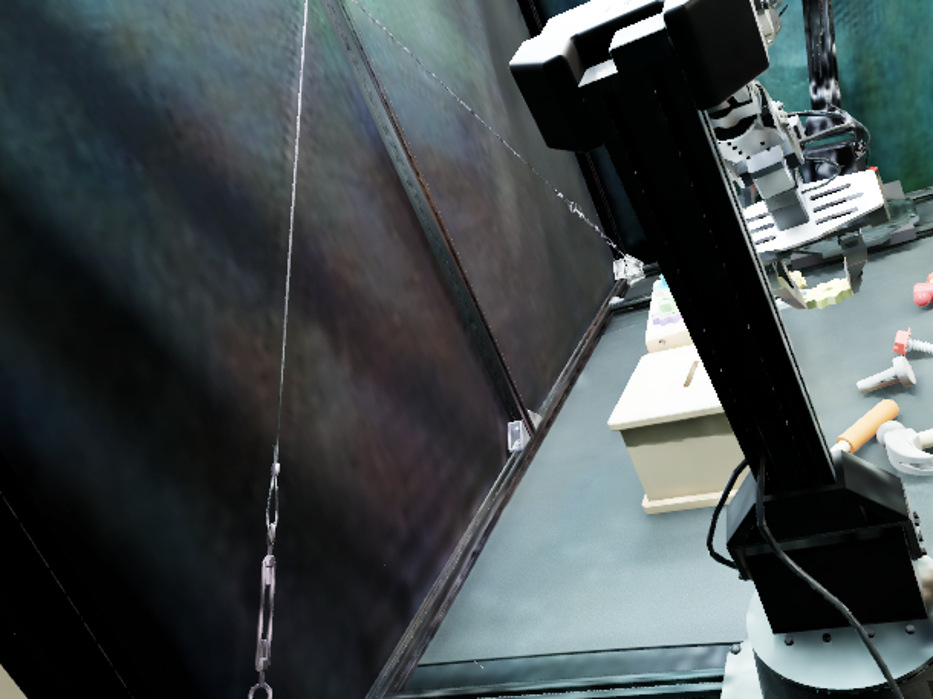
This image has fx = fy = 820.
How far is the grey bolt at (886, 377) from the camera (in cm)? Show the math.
Actual size ≈ 5.8 cm
Endpoints: (858, 387), (911, 369)
Size in the image = √((911 - 858)² + (387 - 369)²) = 56 px
Distance from the camera = focal length × actual size / size in the image = 820 × 5.8 / 56 = 84.9 cm
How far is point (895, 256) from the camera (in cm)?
122.7
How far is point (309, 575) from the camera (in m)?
0.705
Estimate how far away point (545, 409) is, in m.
1.161
